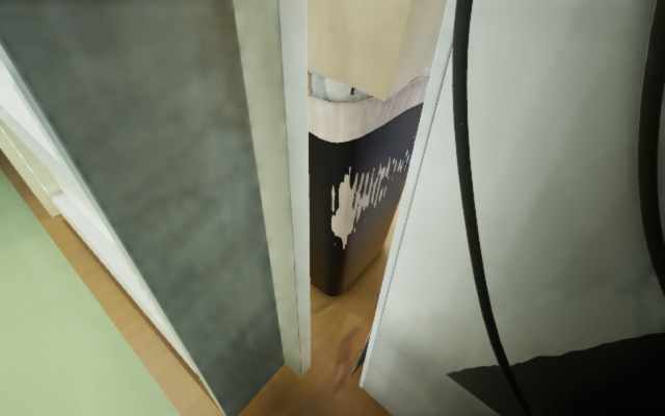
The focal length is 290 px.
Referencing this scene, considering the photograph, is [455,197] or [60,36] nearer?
[60,36]

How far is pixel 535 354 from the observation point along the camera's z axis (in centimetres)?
28.0

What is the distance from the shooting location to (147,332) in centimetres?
69.4

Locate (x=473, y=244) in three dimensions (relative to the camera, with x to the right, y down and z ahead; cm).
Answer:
(10.8, 2.8, 22.4)

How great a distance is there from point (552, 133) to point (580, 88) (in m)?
0.03

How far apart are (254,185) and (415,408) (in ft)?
1.54

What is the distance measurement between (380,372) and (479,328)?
28.1cm

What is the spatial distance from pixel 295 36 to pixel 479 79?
14.0 cm

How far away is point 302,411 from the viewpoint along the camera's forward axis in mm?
585

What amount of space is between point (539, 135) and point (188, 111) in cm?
25.9

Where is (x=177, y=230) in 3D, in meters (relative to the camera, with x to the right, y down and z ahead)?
(-0.148, 0.021, 0.279)

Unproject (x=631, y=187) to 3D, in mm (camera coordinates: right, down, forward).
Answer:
(178, -12, 174)

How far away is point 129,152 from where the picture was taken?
0.710ft

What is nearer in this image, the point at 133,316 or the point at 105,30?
the point at 105,30

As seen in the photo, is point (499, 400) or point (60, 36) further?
point (499, 400)

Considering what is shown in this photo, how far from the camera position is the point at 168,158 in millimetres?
242

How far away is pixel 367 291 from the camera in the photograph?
80.8 cm

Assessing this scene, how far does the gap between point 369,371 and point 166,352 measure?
0.46 metres

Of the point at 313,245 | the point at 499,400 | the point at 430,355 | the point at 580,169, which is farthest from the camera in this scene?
the point at 313,245

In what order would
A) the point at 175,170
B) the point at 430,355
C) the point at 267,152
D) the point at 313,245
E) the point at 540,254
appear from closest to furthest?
the point at 540,254 < the point at 175,170 < the point at 267,152 < the point at 430,355 < the point at 313,245

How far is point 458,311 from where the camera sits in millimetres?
320

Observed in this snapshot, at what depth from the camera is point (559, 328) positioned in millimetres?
250

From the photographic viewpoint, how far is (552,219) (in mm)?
211
